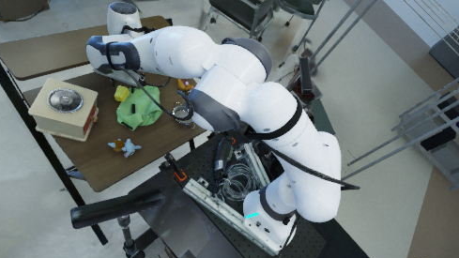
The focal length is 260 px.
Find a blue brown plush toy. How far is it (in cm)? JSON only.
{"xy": [129, 146], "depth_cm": 93.1}
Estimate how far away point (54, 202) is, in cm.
136.9
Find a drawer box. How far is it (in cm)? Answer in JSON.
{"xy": [44, 114], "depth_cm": 78.5}
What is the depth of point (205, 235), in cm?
86.5
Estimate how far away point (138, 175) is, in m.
1.620
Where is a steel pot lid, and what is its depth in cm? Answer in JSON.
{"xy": [62, 103], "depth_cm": 81.8}
